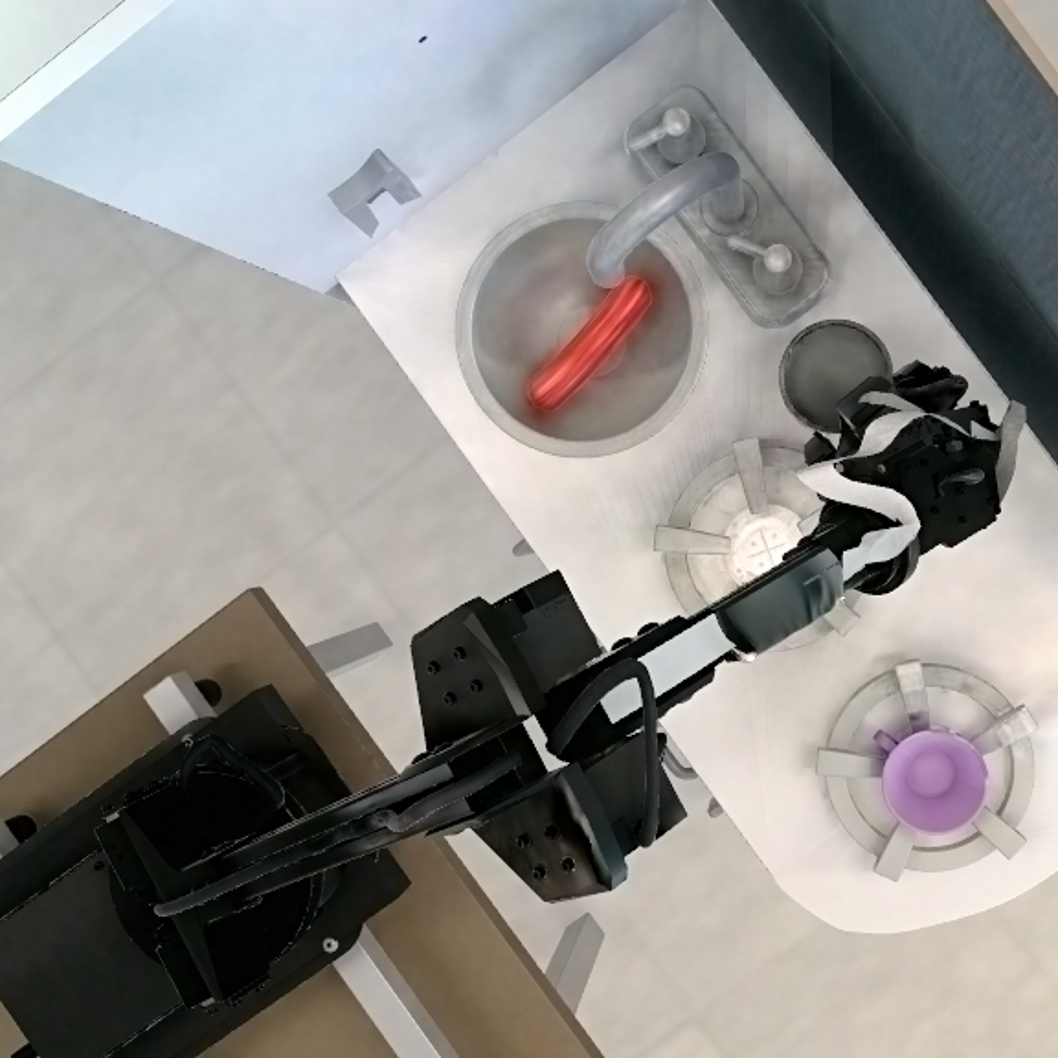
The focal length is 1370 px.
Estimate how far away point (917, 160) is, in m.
0.923
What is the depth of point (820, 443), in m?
0.784
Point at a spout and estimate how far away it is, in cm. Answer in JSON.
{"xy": [601, 269], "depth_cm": 73.5}
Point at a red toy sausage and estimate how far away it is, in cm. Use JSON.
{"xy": [599, 340], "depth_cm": 88.6}
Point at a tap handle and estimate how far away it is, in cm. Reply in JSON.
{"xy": [777, 259], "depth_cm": 80.2}
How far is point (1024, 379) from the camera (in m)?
1.157
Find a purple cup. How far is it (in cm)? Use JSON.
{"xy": [930, 777], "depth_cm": 85.1}
